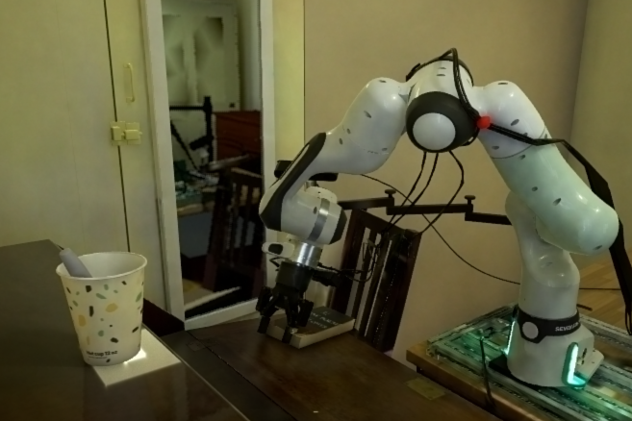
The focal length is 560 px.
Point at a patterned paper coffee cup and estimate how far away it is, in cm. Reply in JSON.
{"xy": [112, 286], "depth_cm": 59.5}
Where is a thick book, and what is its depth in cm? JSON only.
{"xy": [320, 318], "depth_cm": 134.8}
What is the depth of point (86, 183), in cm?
145.6
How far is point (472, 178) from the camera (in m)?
2.607
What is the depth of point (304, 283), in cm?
124.5
